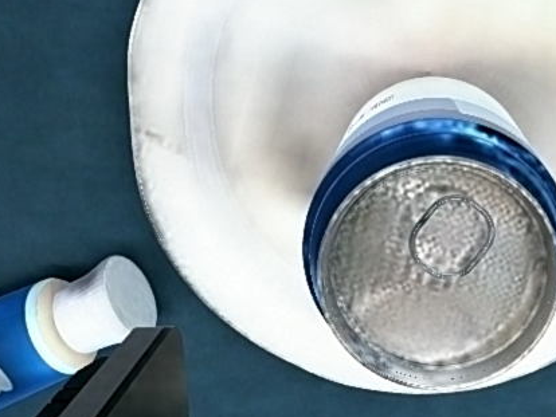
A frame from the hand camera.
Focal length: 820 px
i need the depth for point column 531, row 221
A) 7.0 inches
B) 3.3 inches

A) 7.0 inches

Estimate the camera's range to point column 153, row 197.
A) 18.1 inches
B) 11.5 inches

B) 11.5 inches

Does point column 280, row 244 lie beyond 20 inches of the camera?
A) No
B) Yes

A) No

